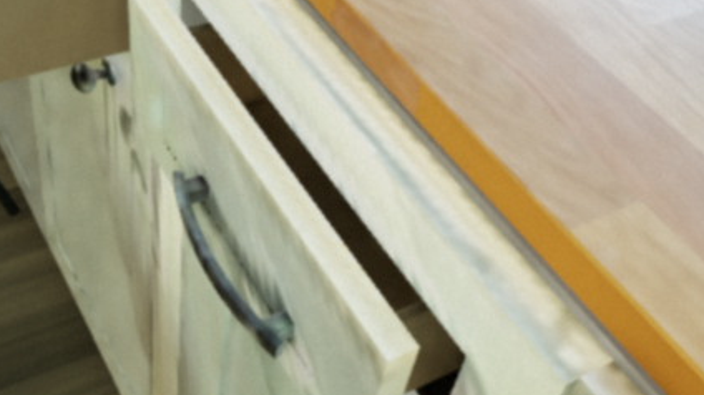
Prompt: the cabinet panel at [19, 140] further from lens than the point at [135, 131]
(yes/no)
Response: yes

Prompt: Which is the far one, the point at [67, 135] or the point at [623, 120]?
Response: point at [67, 135]

Prompt: Verify: the point at [405, 73] has smaller depth from the camera than the point at [298, 372]. (yes/no)
Response: yes

Prompt: What is the depth value of the point at [269, 0]? [inches] Digits only.
Response: 20.5

Prompt: How long would a straight line from the cabinet panel at [19, 140] to the point at [298, 372] be? [inches] Digits only.
Response: 39.3

Prompt: What's the range from the camera to the point at [646, 52]? [inches] Digits only.
Response: 19.1

